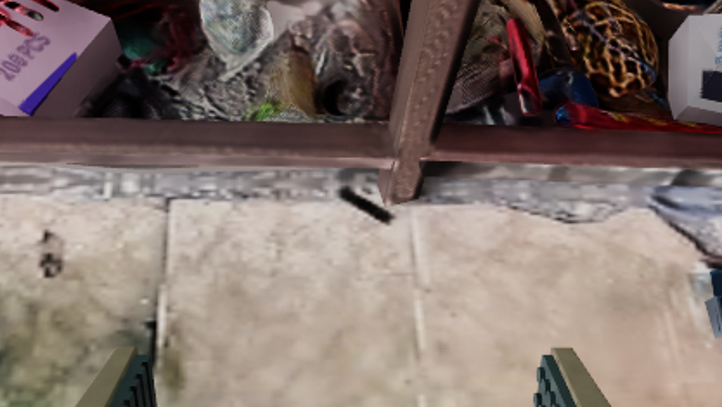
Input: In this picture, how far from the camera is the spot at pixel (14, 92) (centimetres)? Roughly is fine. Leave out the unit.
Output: 82
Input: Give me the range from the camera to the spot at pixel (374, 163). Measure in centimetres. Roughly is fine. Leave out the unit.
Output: 83
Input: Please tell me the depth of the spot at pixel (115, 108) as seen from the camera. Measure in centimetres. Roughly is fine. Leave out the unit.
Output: 91
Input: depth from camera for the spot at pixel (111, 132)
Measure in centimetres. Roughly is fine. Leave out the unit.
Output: 80
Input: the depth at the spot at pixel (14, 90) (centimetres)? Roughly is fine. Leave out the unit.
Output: 82
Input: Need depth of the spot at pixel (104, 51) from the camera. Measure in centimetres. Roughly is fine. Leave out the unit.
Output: 90
